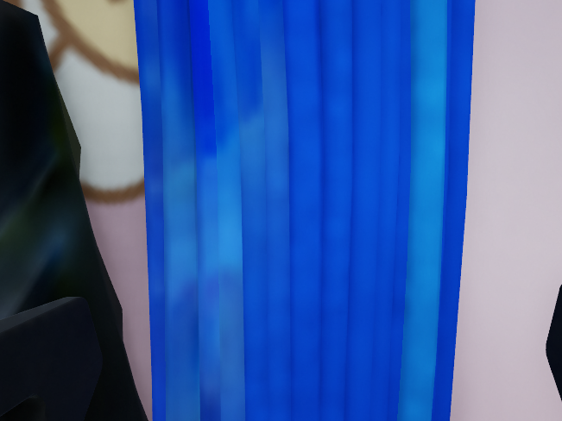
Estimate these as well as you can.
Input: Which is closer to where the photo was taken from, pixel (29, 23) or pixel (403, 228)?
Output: Pixel (403, 228).
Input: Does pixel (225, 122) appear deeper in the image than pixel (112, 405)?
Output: No.
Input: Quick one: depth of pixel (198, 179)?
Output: ~6.4 cm.
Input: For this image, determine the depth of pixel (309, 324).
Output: ~6.3 cm.
